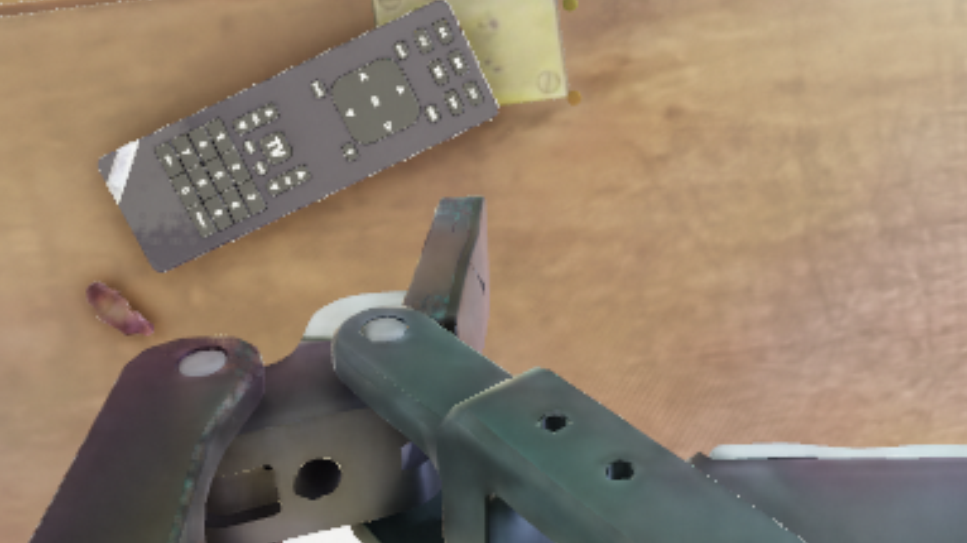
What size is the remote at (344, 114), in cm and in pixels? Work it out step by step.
Physical span ≈ 16.0 cm
Edges: (126, 218), (474, 54)
Span in the image = √((474 - 126)² + (218 - 54)²) = 385 px
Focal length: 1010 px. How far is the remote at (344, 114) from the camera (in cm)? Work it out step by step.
Distance = focal length · physical span / span in the image = 1010 · 16.0 / 385 = 42.0 cm
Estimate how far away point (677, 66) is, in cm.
45.6
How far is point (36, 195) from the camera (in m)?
0.446
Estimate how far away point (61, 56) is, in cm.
44.0
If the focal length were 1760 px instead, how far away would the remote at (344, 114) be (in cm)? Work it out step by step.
Distance = focal length · physical span / span in the image = 1760 · 16.0 / 385 = 73.1 cm
